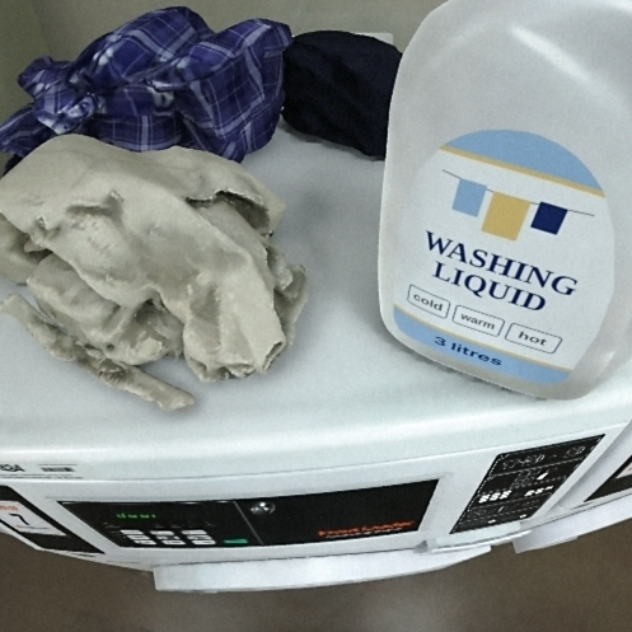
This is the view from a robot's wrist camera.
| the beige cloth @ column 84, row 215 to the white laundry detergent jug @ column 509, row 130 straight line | 0.238 m |
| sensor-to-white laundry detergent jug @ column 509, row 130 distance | 0.132 m |
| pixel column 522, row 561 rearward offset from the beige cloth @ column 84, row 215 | 0.850 m |
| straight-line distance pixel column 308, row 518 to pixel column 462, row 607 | 1.098 m |
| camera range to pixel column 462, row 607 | 1.021 m |
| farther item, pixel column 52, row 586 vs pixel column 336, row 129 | Pixel column 52, row 586 |
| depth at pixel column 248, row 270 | 0.280 m |
